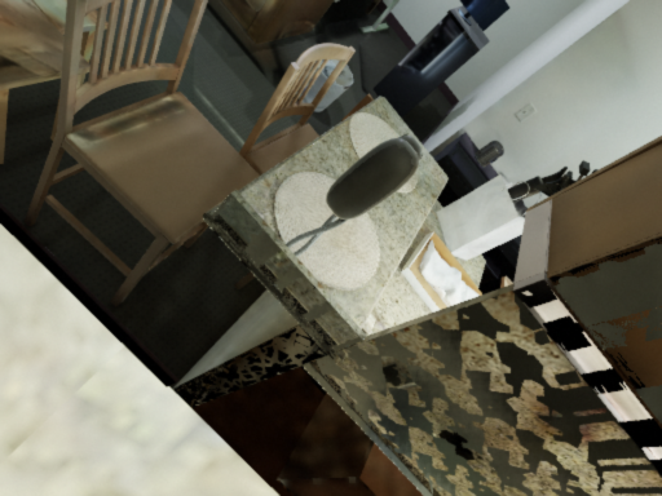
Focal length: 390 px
Prompt: Which is the far one, the white cloth @ [441, 277] or the chair @ [128, 145]?
Response: The white cloth is the more distant one.

Prompt: How far back from the lens is the surface at [238, 275]?
Response: It's about 2.05 m away.

Prompt: Estimate the distance from the camera to the white bag @ [472, 213].
Response: 1.72 m or so.

Prompt: What's the z-distance of the surface at [476, 120] from the camera?
Response: I'd estimate 2.76 m.

Prompt: Does the gap between the lens and the surface at [250, 419] exceed 1 m?
Response: Yes

Prompt: i need the depth for the surface at [656, 47]
Response: I'd say 2.15 m.

